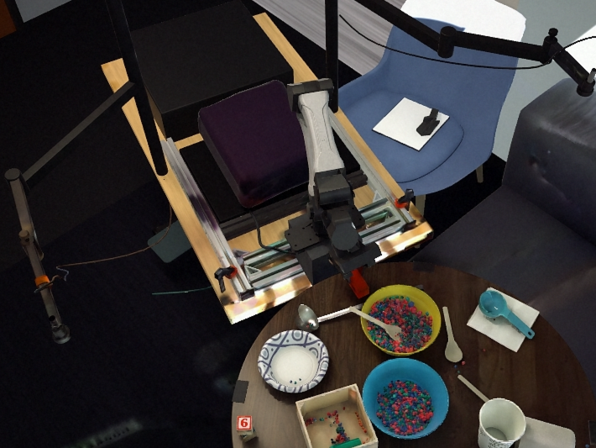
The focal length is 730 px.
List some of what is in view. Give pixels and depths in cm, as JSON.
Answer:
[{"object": "yellow bowl", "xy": [430, 305], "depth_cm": 161.4}, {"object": "white square panel", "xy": [405, 122], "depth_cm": 306.6}, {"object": "paper bowl", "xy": [294, 350], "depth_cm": 161.9}, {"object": "blue bowl", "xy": [439, 390], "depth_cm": 149.5}, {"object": "orange-red block", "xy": [362, 285], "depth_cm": 167.3}]

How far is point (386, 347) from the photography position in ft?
5.142

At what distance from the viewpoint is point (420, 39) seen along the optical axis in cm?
178.3

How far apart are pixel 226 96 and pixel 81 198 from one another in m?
1.355

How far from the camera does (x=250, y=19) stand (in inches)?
96.13

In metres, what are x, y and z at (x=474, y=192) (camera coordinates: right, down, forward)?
(0.795, -0.144, 3.259)

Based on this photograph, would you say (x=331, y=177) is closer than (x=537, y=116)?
Yes

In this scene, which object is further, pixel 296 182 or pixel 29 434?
pixel 29 434

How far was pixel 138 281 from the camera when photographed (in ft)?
9.897

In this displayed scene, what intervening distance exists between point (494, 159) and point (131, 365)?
6.016 ft

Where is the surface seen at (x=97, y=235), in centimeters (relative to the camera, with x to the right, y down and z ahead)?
(-87.4, 5.1, 317.3)

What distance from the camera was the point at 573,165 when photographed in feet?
7.955

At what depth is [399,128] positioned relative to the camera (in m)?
3.039

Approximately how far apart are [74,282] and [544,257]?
1864 millimetres

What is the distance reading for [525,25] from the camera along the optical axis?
274.1 centimetres

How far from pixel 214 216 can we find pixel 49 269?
1322 millimetres

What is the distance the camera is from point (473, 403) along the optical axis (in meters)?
1.524

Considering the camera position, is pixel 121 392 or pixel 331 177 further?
pixel 121 392
